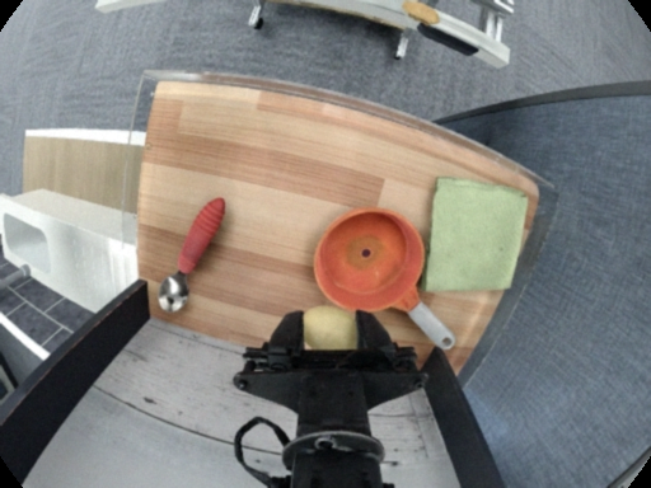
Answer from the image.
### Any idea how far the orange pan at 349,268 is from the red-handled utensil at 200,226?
131 millimeters

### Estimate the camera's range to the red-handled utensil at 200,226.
203 millimeters

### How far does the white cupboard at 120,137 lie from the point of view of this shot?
293 millimeters

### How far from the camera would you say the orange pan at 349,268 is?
230 millimeters

